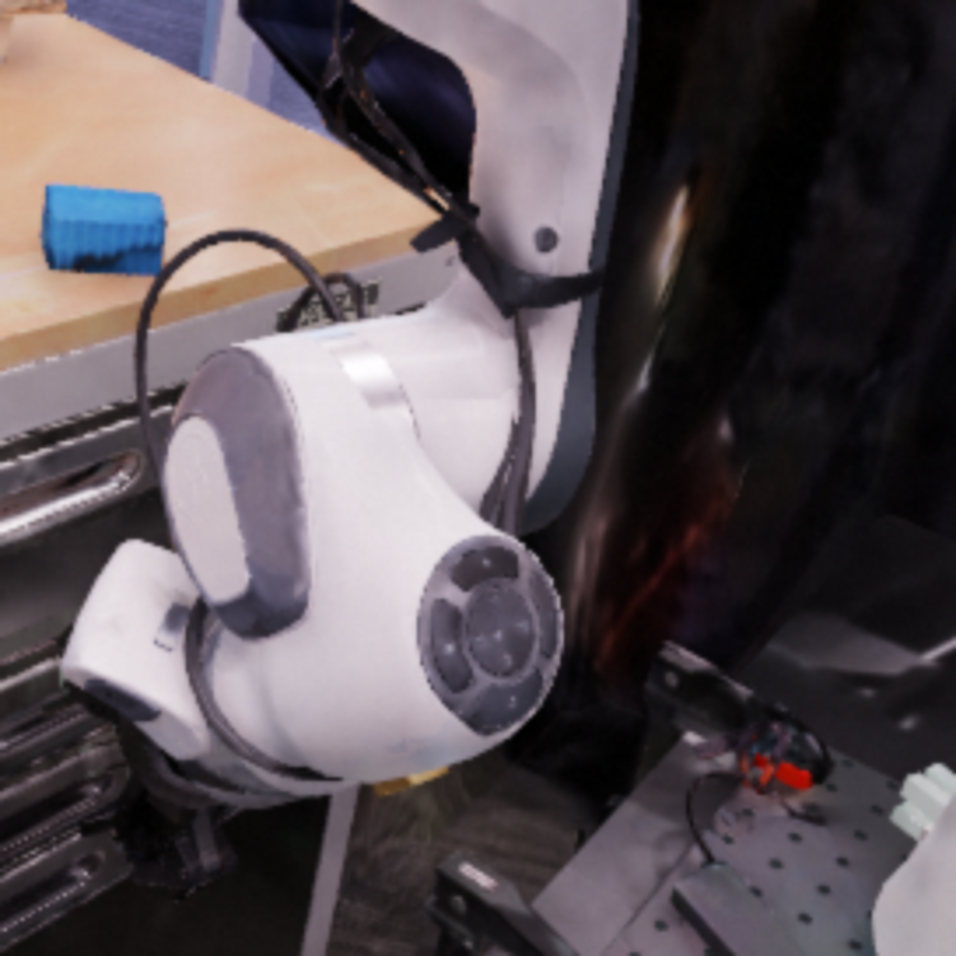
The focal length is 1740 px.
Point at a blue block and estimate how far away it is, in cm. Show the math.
Position in the image: (96, 222)
Endpoints: (42, 225), (163, 238)
Span in pixels = sqrt((163 - 42)^2 + (238 - 225)^2) = 122 px
Actual span: about 6.4 cm
Depth = focal length * actual span / span in pixels = 1740 * 6.4 / 122 = 91.3 cm
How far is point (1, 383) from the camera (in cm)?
86.9
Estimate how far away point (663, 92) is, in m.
1.68
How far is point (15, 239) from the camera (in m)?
0.96
